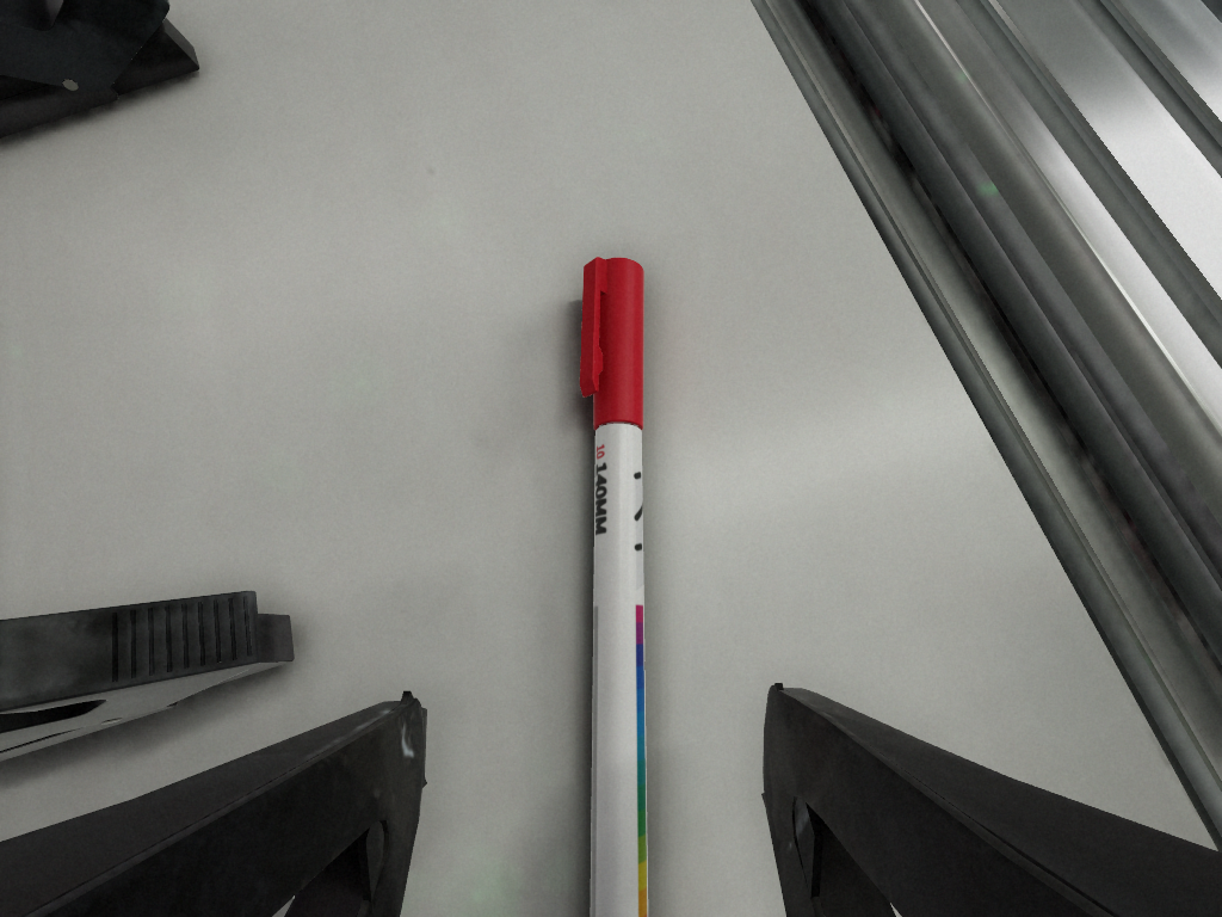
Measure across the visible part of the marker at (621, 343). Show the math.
Actual size ~ 1.4 cm
Endpoints: (581, 343), (644, 344)
Size in pixels = sqrt((644 - 581)**2 + (344 - 343)**2) = 63 px
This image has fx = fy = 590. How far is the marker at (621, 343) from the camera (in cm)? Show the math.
Depth = focal length * actual size / size in pixels = 590 * 1.4 / 63 = 13.1 cm
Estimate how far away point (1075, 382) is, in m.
0.14
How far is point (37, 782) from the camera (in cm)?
11.5
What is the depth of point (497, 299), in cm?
14.6
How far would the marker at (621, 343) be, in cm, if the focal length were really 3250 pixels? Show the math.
Depth = focal length * actual size / size in pixels = 3250 * 1.4 / 63 = 72.2 cm
